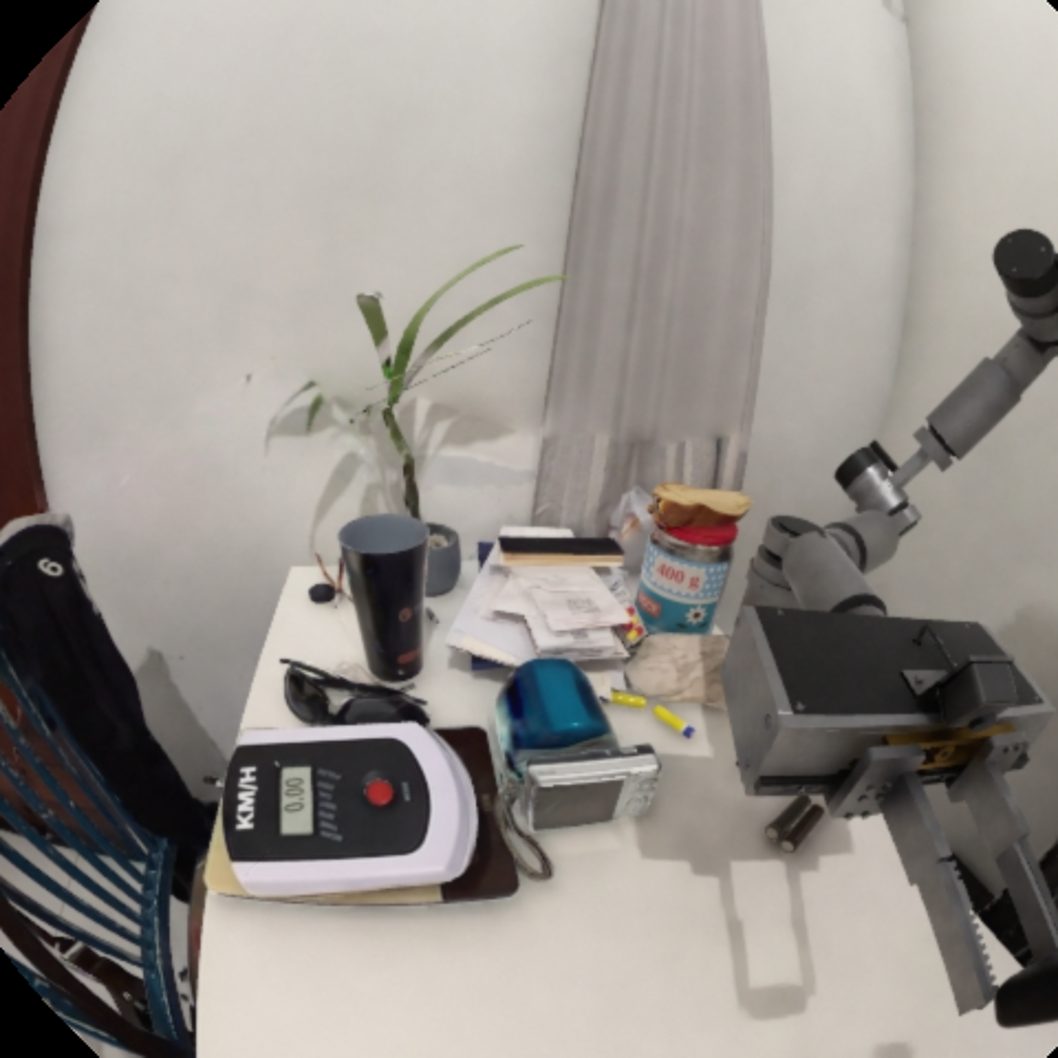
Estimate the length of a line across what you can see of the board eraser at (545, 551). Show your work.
Real size ≈ 14.0 cm
Edges: (498, 551), (623, 551)
Apparent size = 623 - 498 = 125 px
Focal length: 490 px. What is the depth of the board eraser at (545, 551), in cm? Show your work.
Distance = focal length · real size / apparent size = 490 · 14.0 / 125 = 54.9 cm
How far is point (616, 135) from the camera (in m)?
0.467
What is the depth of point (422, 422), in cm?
58.6
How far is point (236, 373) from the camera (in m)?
0.478
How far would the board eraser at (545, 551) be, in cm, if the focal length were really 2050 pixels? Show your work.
Distance = focal length · real size / apparent size = 2050 · 14.0 / 125 = 229.6 cm
